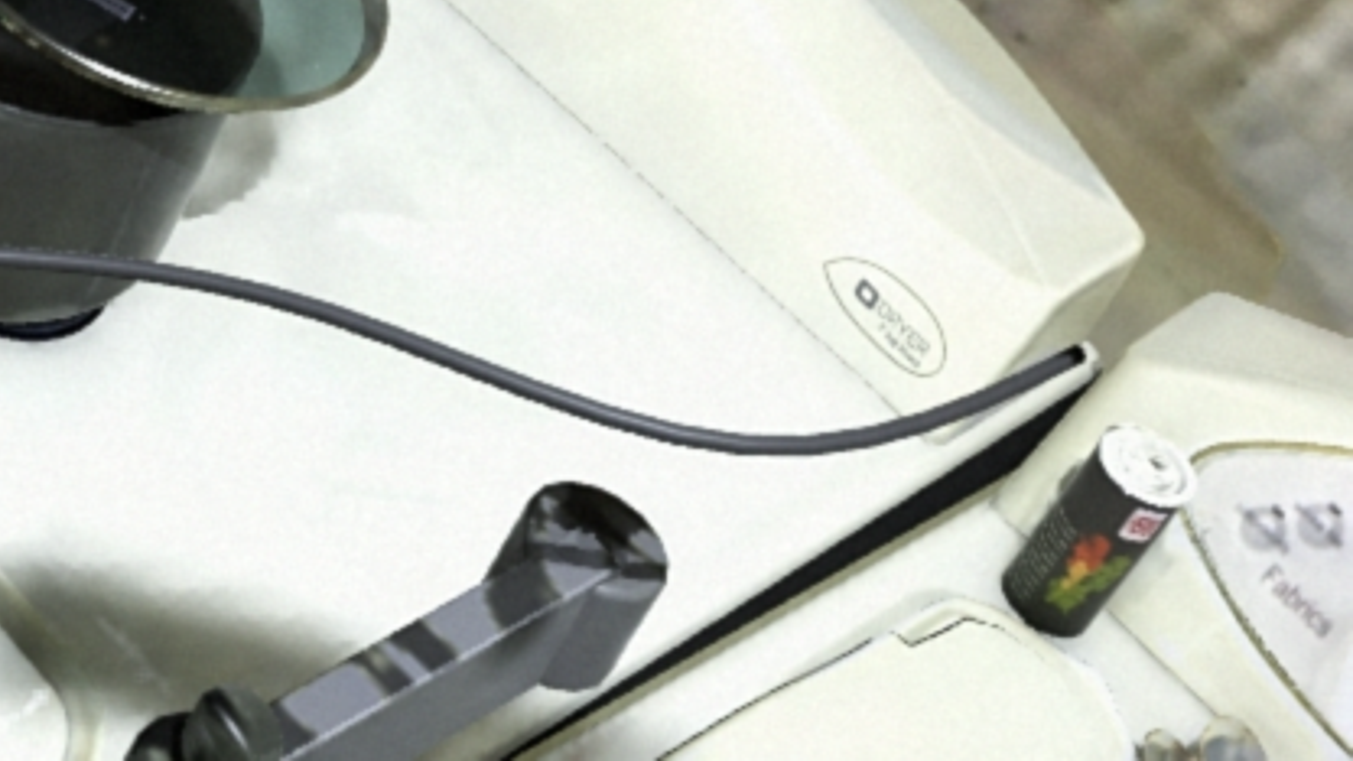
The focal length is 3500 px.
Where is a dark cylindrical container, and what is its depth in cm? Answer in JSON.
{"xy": [1091, 544], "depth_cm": 141.6}
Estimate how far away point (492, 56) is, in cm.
162.8
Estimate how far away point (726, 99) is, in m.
1.584
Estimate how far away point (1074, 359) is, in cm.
84.2
